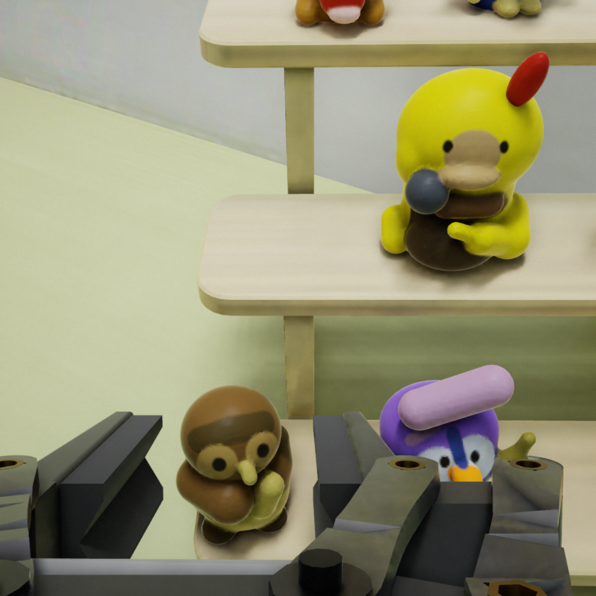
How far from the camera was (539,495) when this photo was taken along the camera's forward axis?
102mm

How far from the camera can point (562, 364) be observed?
0.30 m

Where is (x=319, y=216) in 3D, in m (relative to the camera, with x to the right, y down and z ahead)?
(0.007, -0.026, 0.224)

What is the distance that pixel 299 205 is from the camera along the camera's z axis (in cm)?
22.8

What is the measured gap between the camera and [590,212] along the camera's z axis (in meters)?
0.22

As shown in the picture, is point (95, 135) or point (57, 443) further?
point (95, 135)

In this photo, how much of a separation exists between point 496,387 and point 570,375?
6.25 inches

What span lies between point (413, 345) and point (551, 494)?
21.5 centimetres

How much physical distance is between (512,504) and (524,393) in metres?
0.20

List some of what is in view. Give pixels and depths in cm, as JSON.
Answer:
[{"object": "yellow figurine", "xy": [486, 112], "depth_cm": 17.4}, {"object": "brown owl figurine", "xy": [237, 435], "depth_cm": 17.4}]

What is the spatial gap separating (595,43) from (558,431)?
0.385ft

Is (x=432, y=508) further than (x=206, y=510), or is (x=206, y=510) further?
(x=206, y=510)

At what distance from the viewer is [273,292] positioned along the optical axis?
0.648 feet

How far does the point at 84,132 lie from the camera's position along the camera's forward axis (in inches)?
18.12

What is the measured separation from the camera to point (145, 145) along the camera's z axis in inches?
17.61

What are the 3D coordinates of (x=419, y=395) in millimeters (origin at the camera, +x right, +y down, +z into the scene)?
(29, 23, 166)

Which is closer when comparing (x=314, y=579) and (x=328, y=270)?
(x=314, y=579)

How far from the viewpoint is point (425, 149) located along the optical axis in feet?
0.59
